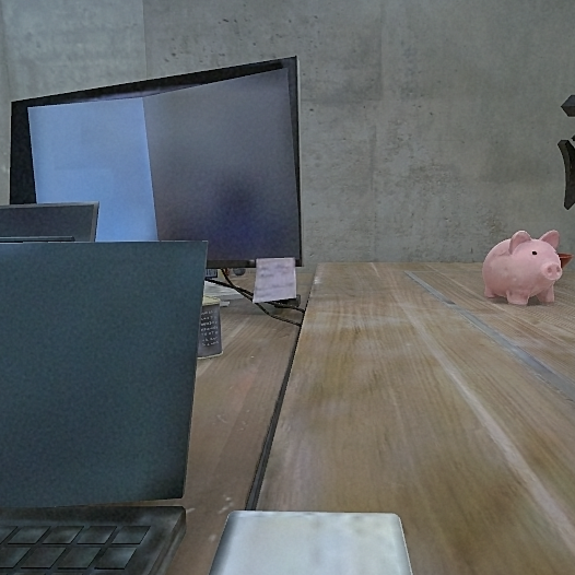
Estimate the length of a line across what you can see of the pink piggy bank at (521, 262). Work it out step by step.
Actual size ≈ 13.1 cm
Endpoints: (521, 230), (521, 304)
Size in pixels = 304 - 230 = 74 px
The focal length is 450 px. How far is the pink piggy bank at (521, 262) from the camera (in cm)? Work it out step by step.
Depth = focal length * actual size / size in pixels = 450 * 13.1 / 74 = 79.7 cm
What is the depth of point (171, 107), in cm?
84.2
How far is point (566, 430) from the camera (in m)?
0.352
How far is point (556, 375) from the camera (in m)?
0.467
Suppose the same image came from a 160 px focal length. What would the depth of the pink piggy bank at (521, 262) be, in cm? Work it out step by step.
Depth = focal length * actual size / size in pixels = 160 * 13.1 / 74 = 28.3 cm
